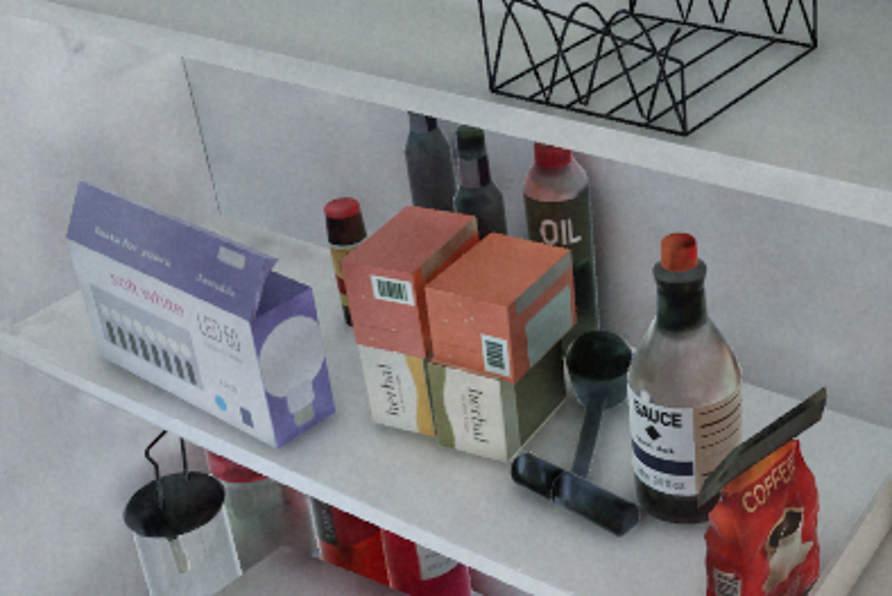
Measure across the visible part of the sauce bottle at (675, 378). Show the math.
True size ~ 8.6 cm
Opposite edges: (627, 378), (742, 378)
Apparent size = 742 - 627 = 115 px
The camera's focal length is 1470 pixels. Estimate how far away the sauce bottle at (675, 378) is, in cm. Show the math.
Depth = focal length * true size / apparent size = 1470 * 8.6 / 115 = 109.9 cm
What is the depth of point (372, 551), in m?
1.661
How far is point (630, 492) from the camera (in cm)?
118.1
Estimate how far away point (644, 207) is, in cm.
128.1
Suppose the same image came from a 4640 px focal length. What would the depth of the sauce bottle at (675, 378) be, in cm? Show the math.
Depth = focal length * true size / apparent size = 4640 * 8.6 / 115 = 347.0 cm
